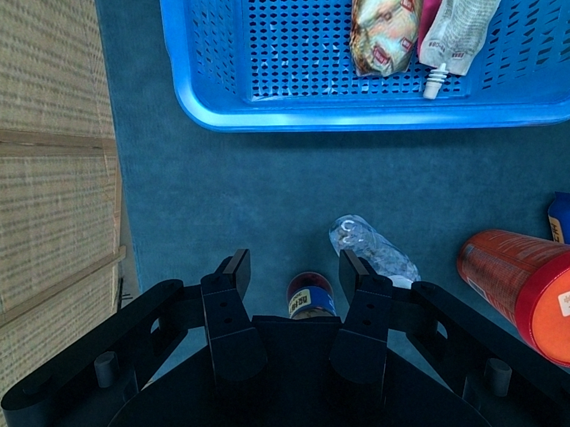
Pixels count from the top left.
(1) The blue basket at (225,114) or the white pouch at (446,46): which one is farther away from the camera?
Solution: The white pouch
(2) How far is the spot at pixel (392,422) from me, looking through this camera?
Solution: Around 4.9 cm
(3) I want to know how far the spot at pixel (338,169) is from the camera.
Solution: Around 31.4 cm
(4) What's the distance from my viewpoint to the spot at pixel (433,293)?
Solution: Around 9.5 cm
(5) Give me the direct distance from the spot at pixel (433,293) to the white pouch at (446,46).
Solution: Around 28.0 cm
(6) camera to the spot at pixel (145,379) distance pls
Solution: Around 8.3 cm
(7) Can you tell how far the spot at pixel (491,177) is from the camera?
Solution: Around 31.1 cm
